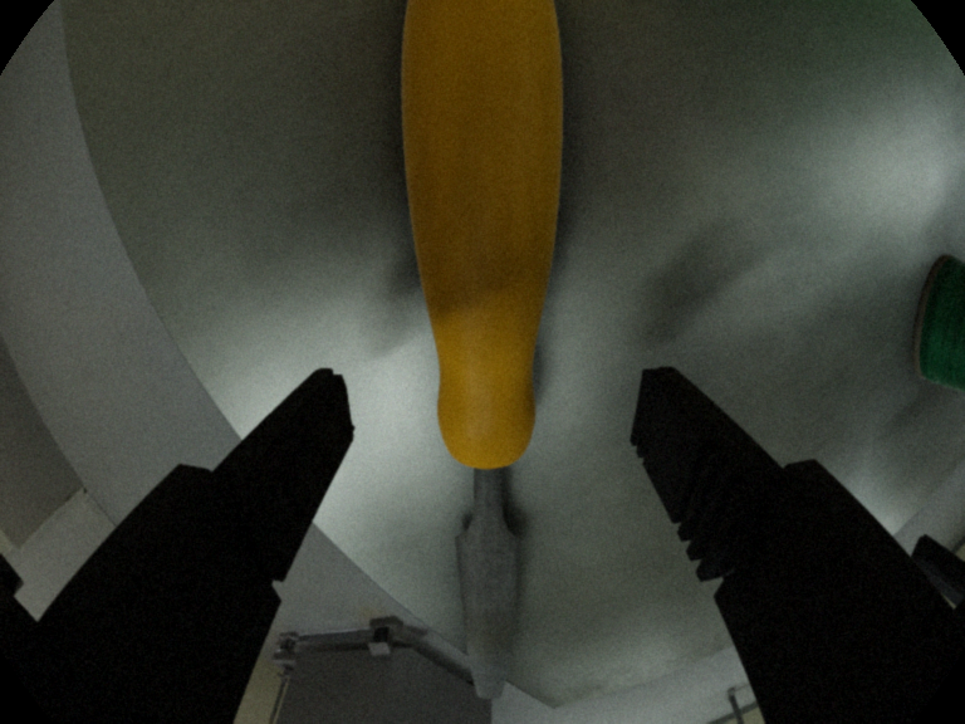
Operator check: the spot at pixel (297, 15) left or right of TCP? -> Left, I think.
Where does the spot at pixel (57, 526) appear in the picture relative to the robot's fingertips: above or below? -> In the picture, the spot at pixel (57, 526) is below the robot's fingertips.
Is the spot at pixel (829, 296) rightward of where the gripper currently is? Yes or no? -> Yes
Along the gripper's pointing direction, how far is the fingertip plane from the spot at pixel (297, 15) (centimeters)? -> 2.2 cm or so.
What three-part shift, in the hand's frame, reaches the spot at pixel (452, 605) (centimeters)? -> 1.5 cm left, 10.3 cm down and 2.1 cm forward from the fingertips.
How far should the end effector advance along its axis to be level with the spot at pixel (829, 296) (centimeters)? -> 2.3 cm.
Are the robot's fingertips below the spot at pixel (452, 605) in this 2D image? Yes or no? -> No.
